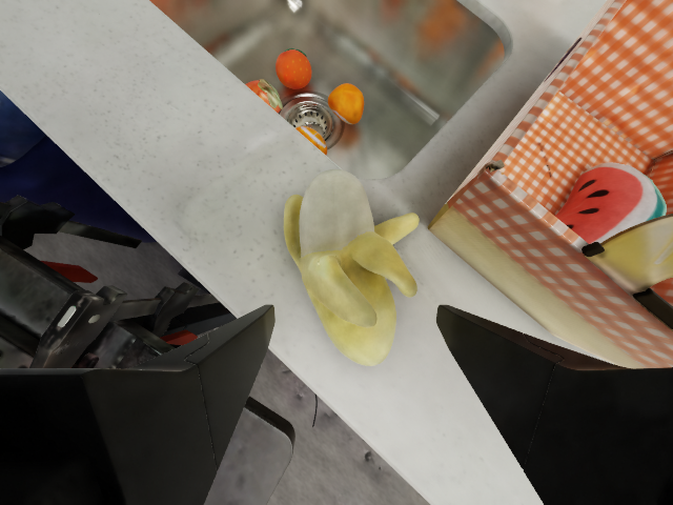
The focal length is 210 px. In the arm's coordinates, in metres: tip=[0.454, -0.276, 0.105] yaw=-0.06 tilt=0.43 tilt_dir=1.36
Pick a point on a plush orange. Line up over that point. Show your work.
Plush orange: pixel (345, 109)
Going straight down, the gripper lands at: (351, 312)
Error right in the image ~ 0.018 m, after correcting for the viewing angle (in raw pixels, the point is left of the landing spot)
Error up in the image ~ 0.281 m
Image right, in the arm's axes = (cos(yaw), sin(yaw)) = (cos(-0.06), sin(-0.06)) = (0.998, -0.060)
Image up, in the arm's axes = (-sin(yaw), cos(yaw)) = (0.060, 0.998)
Move = error right * image right + error up * image up = 0.018 * (0.998, -0.060) + 0.281 * (0.060, 0.998) = (0.035, 0.279) m
Target = tip + move = (0.454, -0.276) + (0.035, 0.279) = (0.489, 0.003) m
Length of the move = sqrt(0.035**2 + 0.279**2) = 0.281 m
Lined up already (within 0.02 m)? 0.281 >= 0.02, so no
